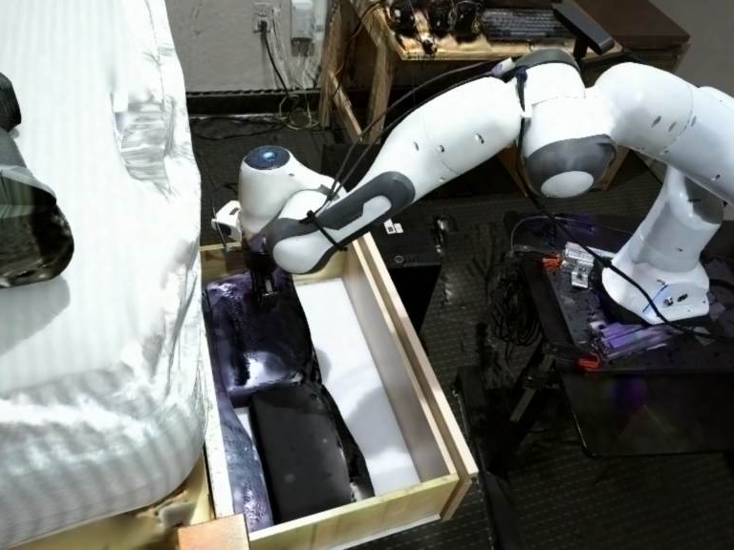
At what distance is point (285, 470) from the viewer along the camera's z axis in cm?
102.5

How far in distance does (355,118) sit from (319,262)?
1.560 m

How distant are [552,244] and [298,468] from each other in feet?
2.363

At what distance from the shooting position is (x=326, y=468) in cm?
103.6

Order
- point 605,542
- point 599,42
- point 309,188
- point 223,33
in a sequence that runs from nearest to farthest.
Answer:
point 309,188 < point 599,42 < point 605,542 < point 223,33

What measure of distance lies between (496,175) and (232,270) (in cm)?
172.5

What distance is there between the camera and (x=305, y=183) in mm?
969

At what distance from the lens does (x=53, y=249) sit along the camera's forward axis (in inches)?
19.59

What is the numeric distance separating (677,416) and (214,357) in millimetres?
849

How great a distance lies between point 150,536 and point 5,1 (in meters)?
0.680

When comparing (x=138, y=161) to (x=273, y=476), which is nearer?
(x=138, y=161)

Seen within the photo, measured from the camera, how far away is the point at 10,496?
0.524 meters

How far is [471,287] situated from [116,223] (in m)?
1.758

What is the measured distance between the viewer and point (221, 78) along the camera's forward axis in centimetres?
261.2

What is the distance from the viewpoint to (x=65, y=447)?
0.527m

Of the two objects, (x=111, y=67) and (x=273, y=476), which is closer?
(x=111, y=67)

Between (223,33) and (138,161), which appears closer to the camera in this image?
(138,161)

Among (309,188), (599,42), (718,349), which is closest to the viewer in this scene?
(309,188)

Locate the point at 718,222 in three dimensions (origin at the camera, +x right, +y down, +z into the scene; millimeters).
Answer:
(587, -89, 994)

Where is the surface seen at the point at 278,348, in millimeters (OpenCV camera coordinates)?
(-169, 141, 1194)

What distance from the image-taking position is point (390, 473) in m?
1.134

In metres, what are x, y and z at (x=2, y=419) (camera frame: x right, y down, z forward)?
(-0.285, 0.114, 0.500)

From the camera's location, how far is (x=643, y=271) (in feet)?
3.572
